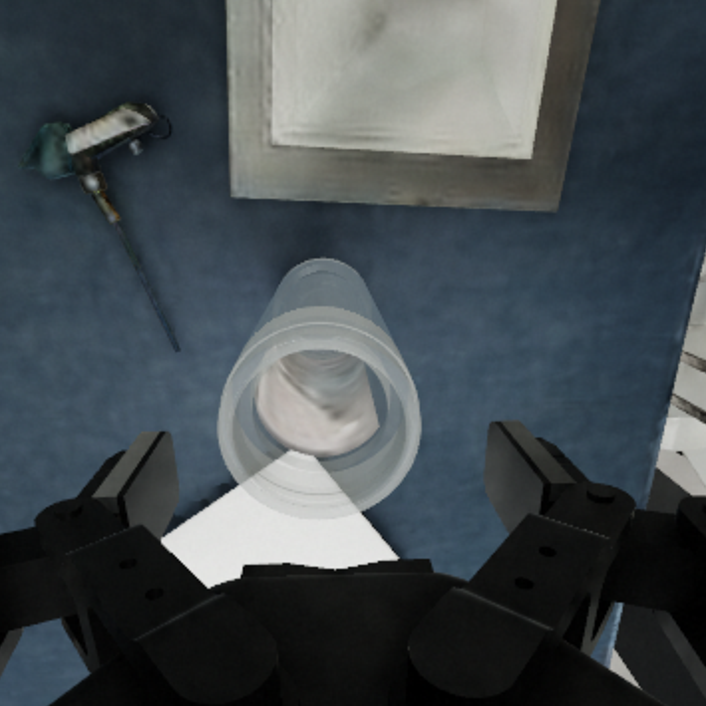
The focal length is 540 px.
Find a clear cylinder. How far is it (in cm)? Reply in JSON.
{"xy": [299, 319], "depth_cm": 16.9}
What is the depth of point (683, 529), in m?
0.096
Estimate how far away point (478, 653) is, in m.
0.059
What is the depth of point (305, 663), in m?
0.069
